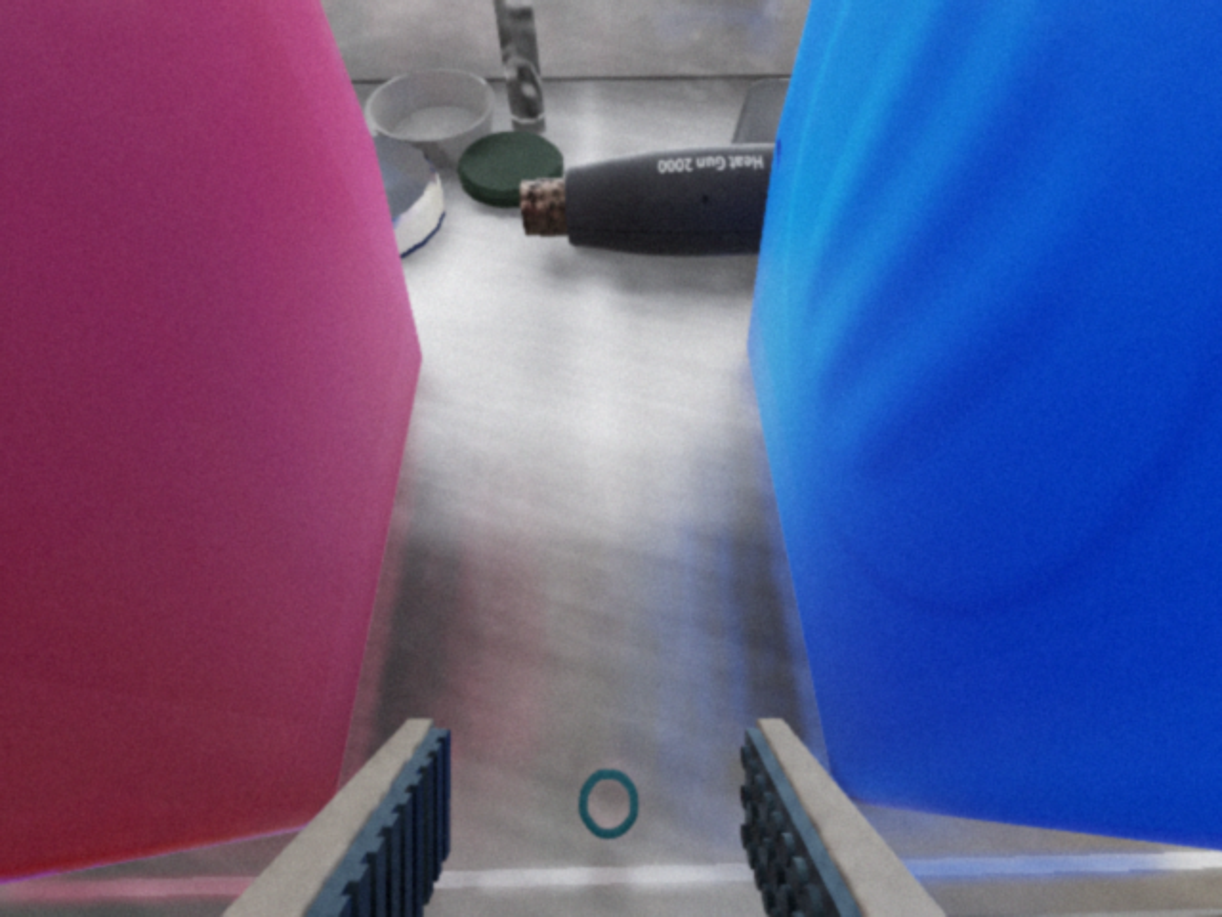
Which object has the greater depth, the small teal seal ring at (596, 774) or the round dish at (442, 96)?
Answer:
round dish
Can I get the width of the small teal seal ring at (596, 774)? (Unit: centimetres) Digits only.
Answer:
2.2
